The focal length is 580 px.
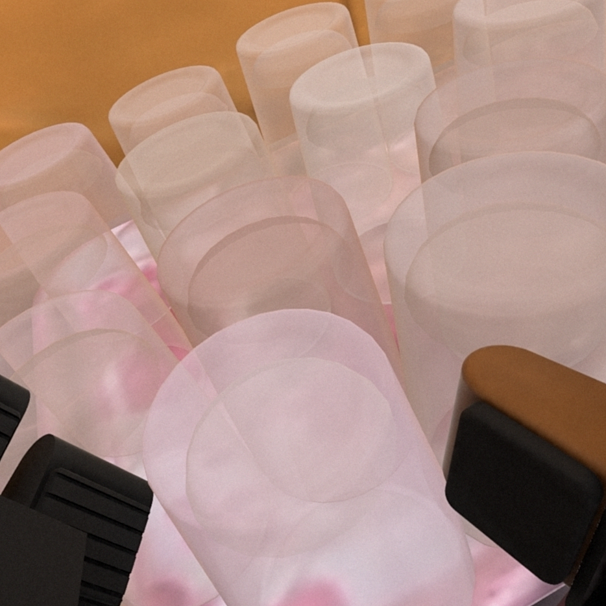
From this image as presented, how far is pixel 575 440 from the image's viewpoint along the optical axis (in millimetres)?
78

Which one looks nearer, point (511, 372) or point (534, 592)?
point (511, 372)

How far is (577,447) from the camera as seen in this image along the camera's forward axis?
7.7cm

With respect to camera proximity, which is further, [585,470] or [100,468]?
[100,468]

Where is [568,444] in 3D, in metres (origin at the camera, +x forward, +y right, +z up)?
(0.078, 0.036, -0.019)

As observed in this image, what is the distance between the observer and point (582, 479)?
2.92 inches

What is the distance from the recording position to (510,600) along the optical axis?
142 millimetres

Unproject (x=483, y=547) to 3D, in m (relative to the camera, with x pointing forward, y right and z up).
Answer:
(0.163, 0.050, -0.068)

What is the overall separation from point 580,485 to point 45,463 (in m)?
0.086

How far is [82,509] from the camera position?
0.337 ft

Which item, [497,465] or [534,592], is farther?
[534,592]

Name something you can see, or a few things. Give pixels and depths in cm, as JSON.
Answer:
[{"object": "drinking glass", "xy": [250, 451], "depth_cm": 10.2}]

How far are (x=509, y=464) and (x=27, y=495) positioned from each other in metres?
0.079

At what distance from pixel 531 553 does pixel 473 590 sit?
0.073 m

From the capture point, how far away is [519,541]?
86 millimetres

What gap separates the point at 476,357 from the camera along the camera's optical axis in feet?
0.307

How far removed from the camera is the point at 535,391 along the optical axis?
8.6cm
